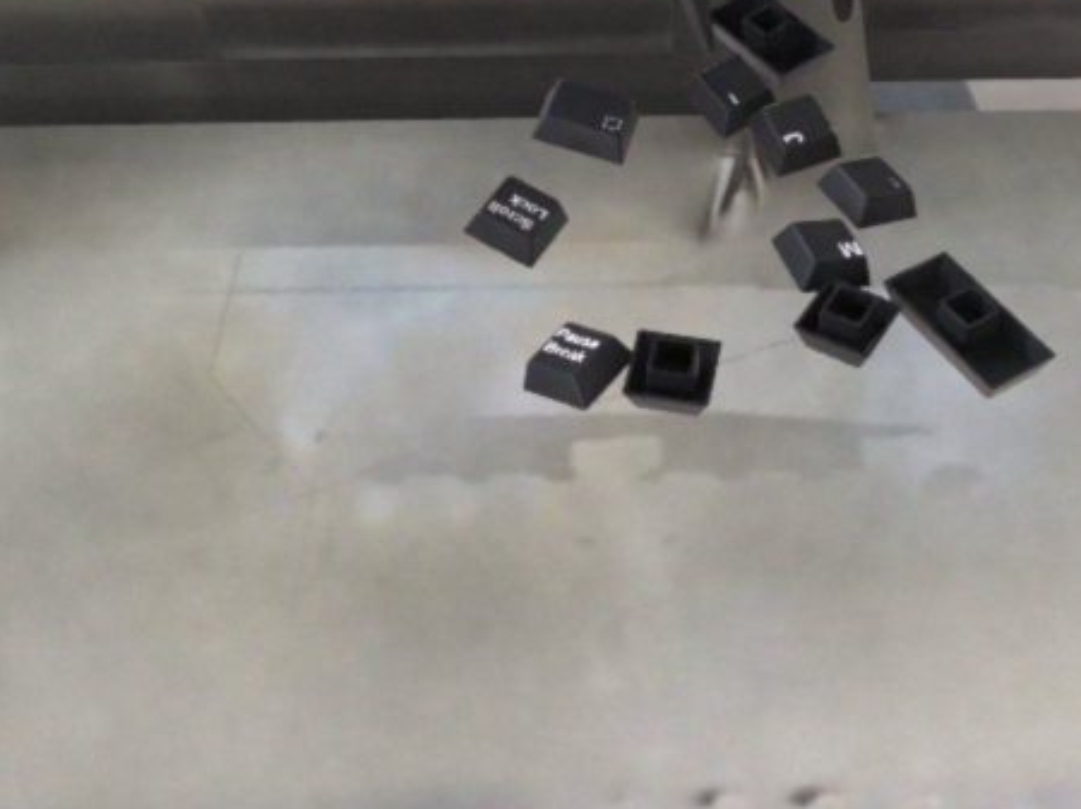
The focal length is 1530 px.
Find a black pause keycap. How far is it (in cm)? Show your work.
Pixel: (560, 366)
Edge pixels: (545, 398), (605, 333)
Size in the image = √((605 - 545)² + (398 - 333)²) = 88 px
Real size ≈ 1.8 cm
Distance = focal length · real size / size in the image = 1530 · 1.8 / 88 = 31.3 cm
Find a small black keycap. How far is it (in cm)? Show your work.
Pixel: (671, 368)
Edge pixels: (629, 364), (712, 381)
Size in the image = √((712 - 629)² + (381 - 364)²) = 85 px
Real size ≈ 1.8 cm
Distance = focal length · real size / size in the image = 1530 · 1.8 / 85 = 32.4 cm
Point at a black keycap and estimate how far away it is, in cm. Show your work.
Pixel: (873, 205)
Edge pixels: (839, 163), (897, 220)
Size in the image = √((897 - 839)² + (220 - 163)²) = 81 px
Real size ≈ 1.9 cm
Distance = focal length · real size / size in the image = 1530 · 1.9 / 81 = 35.9 cm
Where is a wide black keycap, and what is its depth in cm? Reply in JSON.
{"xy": [959, 325], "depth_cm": 32.1}
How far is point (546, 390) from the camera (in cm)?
31.5
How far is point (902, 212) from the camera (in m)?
0.35
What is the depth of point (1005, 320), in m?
0.33
